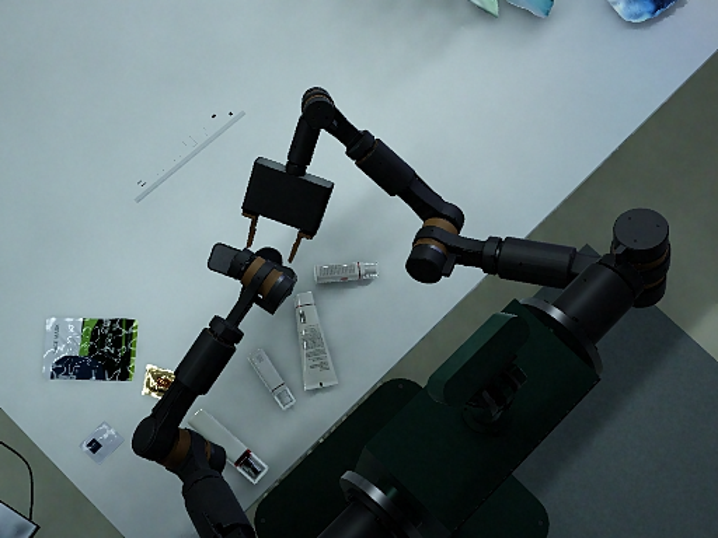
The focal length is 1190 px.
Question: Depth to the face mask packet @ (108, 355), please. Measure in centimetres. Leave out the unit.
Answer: 217

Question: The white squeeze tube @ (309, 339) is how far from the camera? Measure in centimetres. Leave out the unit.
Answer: 219

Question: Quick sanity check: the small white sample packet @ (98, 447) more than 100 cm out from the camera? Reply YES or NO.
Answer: YES.

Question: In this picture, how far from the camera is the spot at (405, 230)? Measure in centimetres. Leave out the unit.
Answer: 231

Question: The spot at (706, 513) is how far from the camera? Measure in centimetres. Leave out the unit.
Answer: 292

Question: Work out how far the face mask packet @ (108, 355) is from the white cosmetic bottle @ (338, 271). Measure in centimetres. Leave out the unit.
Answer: 45

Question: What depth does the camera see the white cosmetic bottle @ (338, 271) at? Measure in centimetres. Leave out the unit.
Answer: 224

